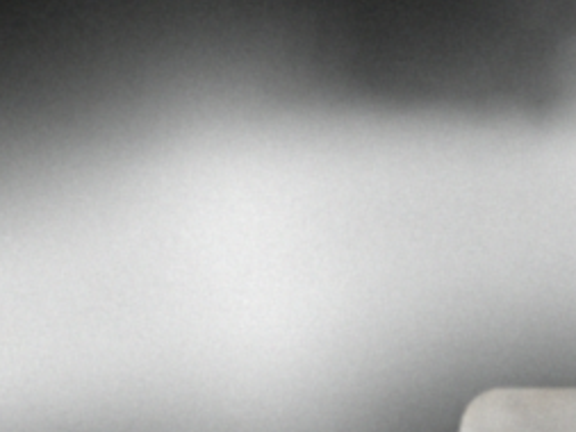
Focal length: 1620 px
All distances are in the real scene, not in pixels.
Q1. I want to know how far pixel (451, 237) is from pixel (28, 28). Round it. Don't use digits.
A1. five centimetres

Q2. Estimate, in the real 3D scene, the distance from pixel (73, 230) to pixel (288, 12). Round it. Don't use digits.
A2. three centimetres

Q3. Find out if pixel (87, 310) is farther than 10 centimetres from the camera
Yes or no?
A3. yes

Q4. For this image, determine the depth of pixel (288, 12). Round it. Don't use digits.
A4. fifteen centimetres

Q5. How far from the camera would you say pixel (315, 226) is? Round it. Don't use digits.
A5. seventeen centimetres

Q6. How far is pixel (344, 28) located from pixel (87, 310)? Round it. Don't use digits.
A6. four centimetres

